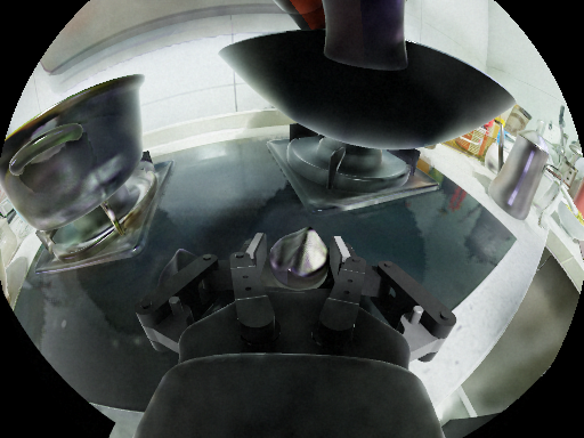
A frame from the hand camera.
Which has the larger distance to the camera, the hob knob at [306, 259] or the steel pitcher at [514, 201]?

steel pitcher

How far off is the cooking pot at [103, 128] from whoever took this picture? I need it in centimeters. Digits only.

12.2

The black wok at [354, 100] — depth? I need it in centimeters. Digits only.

13.2

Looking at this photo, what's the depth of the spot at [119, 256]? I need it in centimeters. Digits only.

15.8

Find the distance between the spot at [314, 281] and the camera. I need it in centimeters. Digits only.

14.0

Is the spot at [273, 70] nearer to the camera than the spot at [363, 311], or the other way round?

spot at [363, 311]

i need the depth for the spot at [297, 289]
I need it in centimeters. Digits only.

14.3

